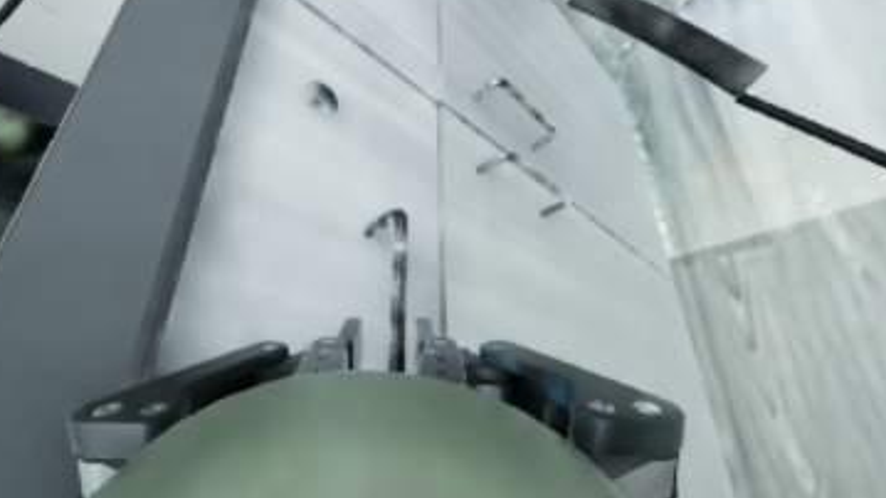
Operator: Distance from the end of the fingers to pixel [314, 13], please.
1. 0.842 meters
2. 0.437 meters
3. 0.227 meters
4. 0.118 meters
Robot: 3
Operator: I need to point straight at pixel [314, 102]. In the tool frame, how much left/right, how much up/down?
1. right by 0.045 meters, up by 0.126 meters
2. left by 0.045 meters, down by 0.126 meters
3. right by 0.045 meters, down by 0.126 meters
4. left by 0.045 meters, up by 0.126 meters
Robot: 4
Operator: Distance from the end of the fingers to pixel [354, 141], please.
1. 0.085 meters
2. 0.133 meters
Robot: 2
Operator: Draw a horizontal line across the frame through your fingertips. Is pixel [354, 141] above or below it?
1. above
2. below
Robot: 1
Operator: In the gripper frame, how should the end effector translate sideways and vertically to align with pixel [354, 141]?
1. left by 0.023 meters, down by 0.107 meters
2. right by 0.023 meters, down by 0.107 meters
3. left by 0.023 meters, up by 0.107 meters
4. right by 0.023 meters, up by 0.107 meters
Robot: 3
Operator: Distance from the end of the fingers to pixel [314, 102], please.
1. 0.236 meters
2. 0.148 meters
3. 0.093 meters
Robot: 2
